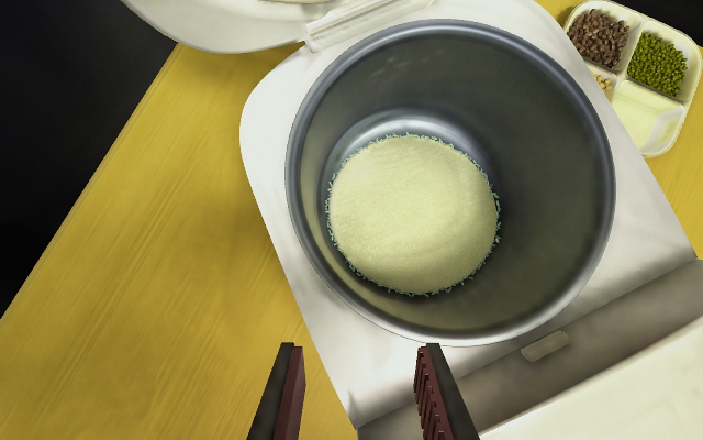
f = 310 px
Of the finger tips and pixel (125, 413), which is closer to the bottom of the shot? Pixel (125, 413) is closer to the bottom edge than the finger tips.
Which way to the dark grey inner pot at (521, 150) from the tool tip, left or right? For the dark grey inner pot at (521, 150), it's right.
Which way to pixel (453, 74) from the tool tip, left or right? For pixel (453, 74), it's right.
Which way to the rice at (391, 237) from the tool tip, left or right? For the rice at (391, 237), it's right.
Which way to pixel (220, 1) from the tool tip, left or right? For pixel (220, 1), it's left.
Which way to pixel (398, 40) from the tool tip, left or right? For pixel (398, 40), it's right.
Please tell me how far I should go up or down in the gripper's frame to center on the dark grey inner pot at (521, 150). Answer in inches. The up/down move of the end effector in its own frame that lines it up with the dark grey inner pot at (521, 150) is 1.3 inches up.
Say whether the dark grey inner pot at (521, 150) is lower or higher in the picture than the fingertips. The dark grey inner pot at (521, 150) is higher in the picture.
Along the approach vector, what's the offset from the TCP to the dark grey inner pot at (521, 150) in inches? 7.5 inches along the approach axis.
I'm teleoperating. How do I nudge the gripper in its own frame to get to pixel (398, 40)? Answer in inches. The fingertips will meet pixel (398, 40) after a gripper-frame move of 1.1 inches to the right, 4.4 inches up and 6.3 inches forward.
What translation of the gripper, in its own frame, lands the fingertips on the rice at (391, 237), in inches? Measured from the fingertips in the gripper's frame, the rice at (391, 237) lies 1.4 inches to the right, 1.7 inches down and 7.0 inches forward.
